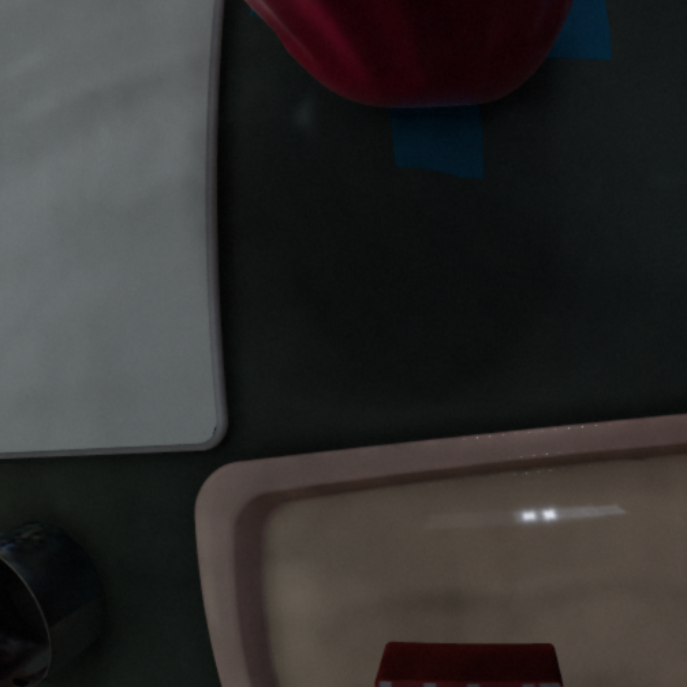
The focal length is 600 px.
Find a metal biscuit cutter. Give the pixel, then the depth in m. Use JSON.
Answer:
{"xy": [11, 653], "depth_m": 0.182}

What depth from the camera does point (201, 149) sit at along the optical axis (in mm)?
177

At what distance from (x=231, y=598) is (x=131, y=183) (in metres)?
0.133

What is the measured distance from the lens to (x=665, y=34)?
5.90 inches

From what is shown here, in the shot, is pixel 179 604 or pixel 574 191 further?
pixel 179 604

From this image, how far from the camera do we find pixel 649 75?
0.151 metres

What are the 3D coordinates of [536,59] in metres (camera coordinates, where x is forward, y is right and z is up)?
(0.129, 0.044, 0.071)

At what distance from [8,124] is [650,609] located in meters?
0.280

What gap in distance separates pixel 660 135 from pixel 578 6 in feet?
0.163

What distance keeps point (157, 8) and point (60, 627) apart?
20.8 centimetres

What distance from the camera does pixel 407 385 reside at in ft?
0.547

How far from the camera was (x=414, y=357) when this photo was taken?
166 millimetres

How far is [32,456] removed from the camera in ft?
0.633

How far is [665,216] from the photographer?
0.150 metres

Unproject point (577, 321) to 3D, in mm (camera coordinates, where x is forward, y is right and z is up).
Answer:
(156, 64, 7)

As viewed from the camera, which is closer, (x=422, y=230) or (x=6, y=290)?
(x=422, y=230)

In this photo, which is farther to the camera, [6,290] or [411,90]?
[6,290]

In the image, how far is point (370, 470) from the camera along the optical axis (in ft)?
0.514
